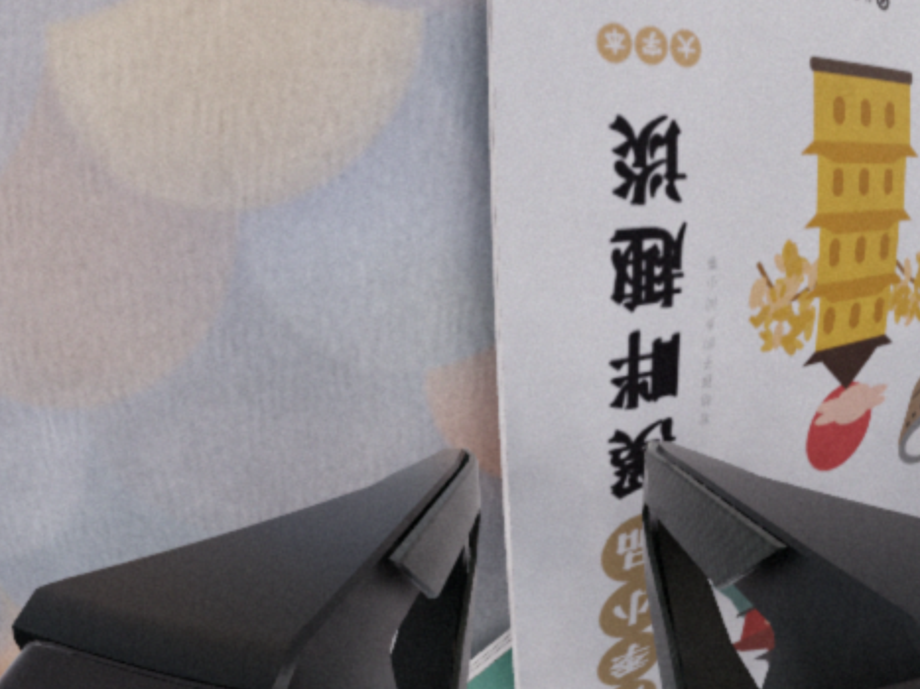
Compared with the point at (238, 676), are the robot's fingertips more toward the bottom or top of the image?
top
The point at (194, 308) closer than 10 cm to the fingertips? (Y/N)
Y
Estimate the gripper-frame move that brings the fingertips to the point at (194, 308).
6.5 cm left, 3.0 cm up and 0.6 cm forward
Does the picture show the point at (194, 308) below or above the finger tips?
above
